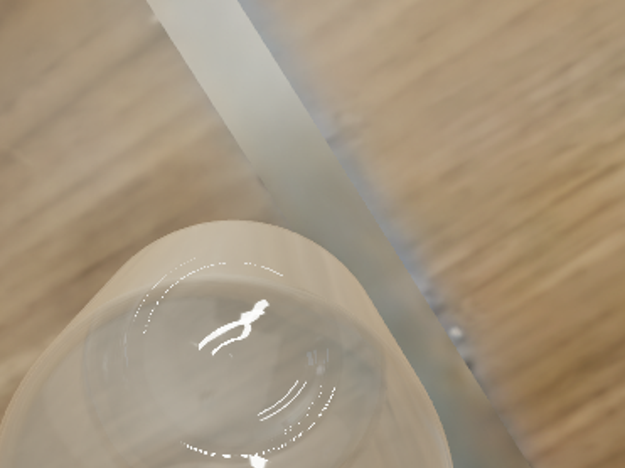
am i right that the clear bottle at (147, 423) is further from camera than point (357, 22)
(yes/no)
no

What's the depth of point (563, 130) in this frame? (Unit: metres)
That's 0.230 metres.

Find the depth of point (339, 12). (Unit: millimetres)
Depth: 225 millimetres.

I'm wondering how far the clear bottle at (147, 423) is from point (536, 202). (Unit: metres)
Straight line: 0.135 metres.

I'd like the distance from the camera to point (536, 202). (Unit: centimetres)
23.1 centimetres.

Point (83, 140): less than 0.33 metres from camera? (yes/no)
yes

